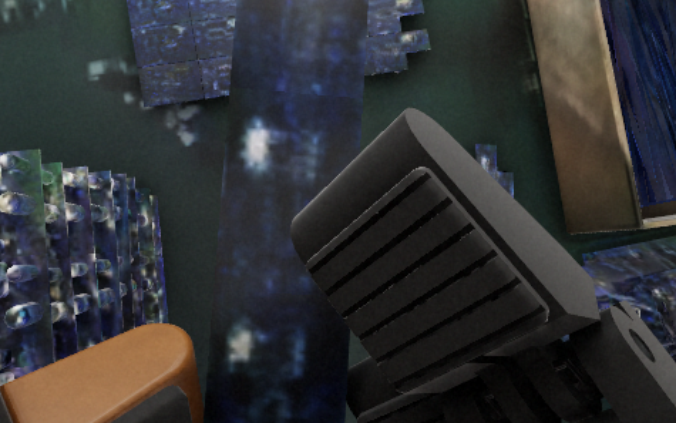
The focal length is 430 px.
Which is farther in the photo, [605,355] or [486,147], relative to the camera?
[486,147]

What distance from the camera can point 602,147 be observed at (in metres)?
0.288

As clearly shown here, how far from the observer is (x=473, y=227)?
0.152 ft

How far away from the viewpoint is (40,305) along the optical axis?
15.3 cm

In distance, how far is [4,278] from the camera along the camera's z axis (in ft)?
0.491

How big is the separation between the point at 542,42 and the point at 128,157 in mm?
312

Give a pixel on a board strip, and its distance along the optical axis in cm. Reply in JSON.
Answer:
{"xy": [377, 59], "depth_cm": 30.8}

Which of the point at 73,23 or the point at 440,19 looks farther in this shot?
the point at 440,19

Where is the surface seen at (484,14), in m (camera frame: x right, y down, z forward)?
(0.111, -0.151, 0.340)

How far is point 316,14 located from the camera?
0.290 ft

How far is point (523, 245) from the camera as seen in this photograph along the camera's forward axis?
5.0 centimetres

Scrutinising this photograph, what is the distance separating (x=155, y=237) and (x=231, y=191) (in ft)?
0.744

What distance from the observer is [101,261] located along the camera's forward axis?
0.194 metres

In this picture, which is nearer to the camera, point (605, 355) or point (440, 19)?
point (605, 355)

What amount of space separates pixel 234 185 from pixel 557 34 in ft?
1.024

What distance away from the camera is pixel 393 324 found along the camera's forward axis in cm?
5.2

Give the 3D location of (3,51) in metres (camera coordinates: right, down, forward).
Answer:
(-0.230, -0.110, 0.275)

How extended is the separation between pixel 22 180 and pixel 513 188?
294mm
